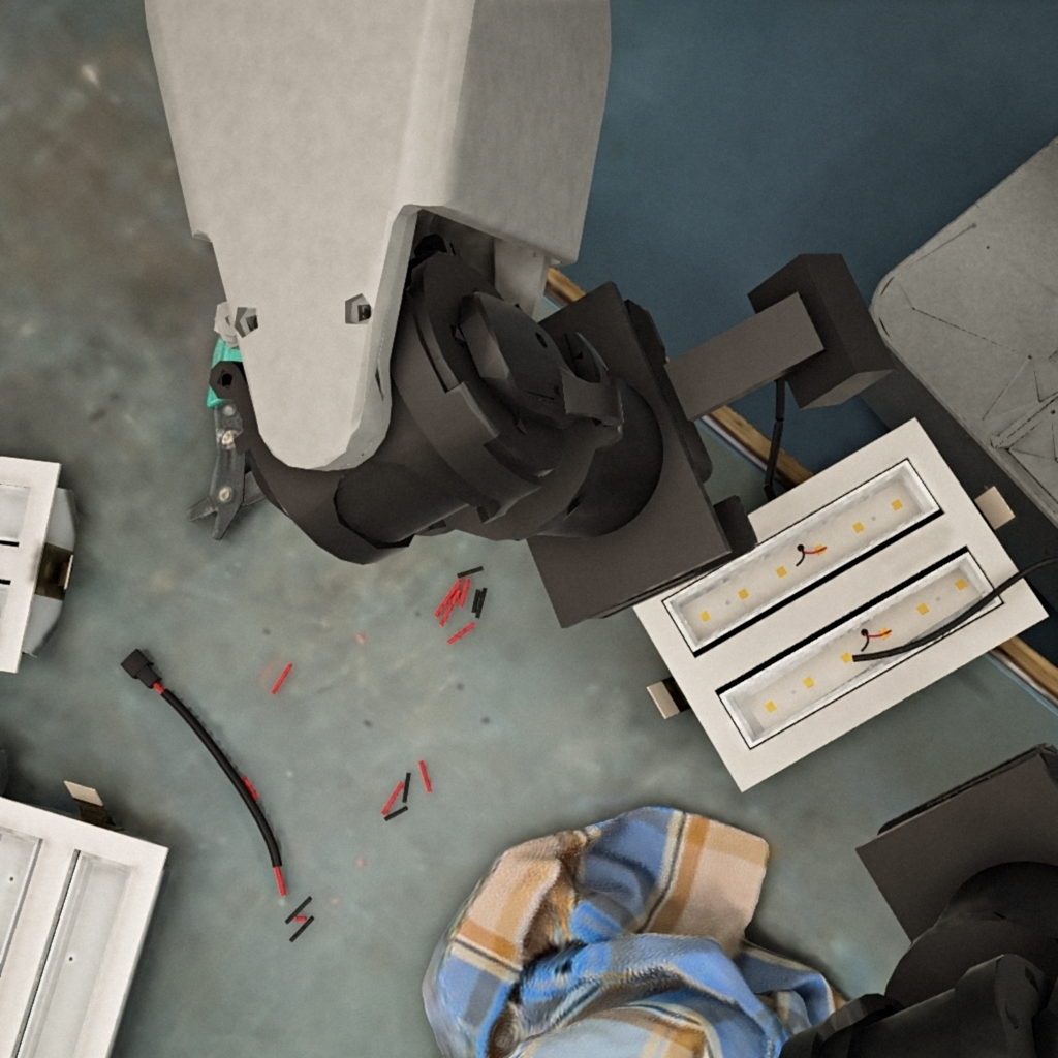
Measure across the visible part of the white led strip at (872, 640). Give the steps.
Actual size ≈ 11.2 cm
Edges: (755, 716), (969, 579)
Size in the image = sqrt((969 - 755)^2 + (716 - 579)^2) = 254 px
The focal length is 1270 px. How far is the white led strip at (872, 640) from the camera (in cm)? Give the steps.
Distance = focal length * actual size / size in the image = 1270 * 11.2 / 254 = 56.0 cm
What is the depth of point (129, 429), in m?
0.667
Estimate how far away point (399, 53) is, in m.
0.275
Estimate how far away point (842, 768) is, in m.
0.586
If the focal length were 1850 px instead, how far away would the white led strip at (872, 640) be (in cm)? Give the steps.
Distance = focal length * actual size / size in the image = 1850 * 11.2 / 254 = 81.6 cm
